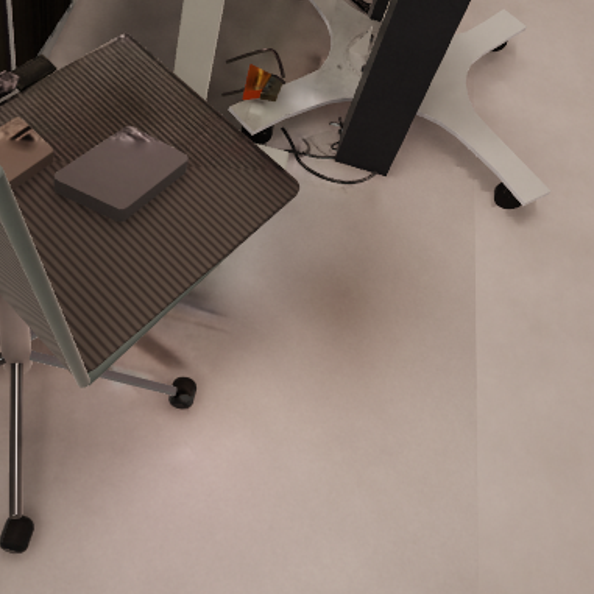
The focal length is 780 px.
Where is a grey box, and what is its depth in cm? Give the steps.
Pixel: (153, 162)
Edges: (79, 203), (167, 145)
Span in the image = sqrt((167 - 79)^2 + (203 - 145)^2) = 105 px
Actual span: about 17.5 cm
Distance = focal length * actual span / span in the image = 780 * 17.5 / 105 = 130.0 cm
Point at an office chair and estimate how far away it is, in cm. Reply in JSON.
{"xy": [61, 286], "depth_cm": 111.1}
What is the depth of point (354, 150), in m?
1.979
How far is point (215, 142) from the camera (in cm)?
133.6
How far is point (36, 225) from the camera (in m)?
1.163
